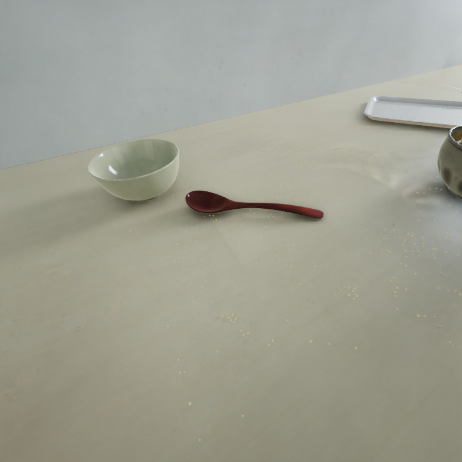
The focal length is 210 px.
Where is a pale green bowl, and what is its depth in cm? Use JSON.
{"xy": [115, 169], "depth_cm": 32.7}
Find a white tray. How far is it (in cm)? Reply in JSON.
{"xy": [440, 115], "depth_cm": 49.1}
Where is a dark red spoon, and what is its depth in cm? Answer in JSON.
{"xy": [207, 200], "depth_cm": 29.3}
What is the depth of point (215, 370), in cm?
15.6
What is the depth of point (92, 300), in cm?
20.1
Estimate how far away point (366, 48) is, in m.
0.64
